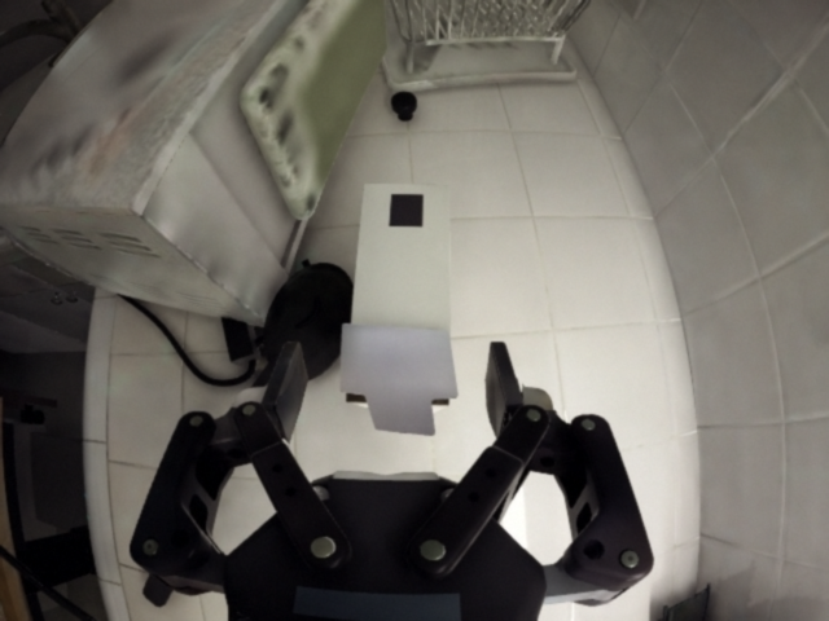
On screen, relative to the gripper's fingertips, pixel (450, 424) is lower.
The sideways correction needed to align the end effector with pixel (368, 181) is 4 cm left.
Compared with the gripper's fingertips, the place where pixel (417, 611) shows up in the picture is lower.
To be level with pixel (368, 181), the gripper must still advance 23 cm.
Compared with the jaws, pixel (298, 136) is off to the left.
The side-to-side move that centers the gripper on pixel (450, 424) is 4 cm right.
